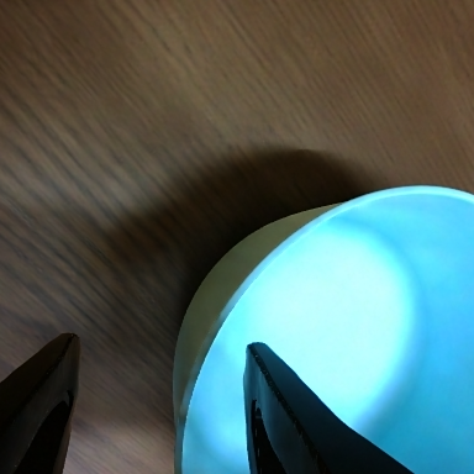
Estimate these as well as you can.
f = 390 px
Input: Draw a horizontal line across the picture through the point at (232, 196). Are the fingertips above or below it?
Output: Below
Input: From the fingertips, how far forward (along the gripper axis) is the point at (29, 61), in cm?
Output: 4.5 centimetres
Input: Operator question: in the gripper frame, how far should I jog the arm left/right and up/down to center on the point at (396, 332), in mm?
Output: 88 millimetres right and 31 millimetres down
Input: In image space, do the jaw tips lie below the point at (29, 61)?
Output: Yes
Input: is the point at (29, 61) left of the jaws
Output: Yes
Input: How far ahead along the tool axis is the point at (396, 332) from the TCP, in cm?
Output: 4.4 centimetres
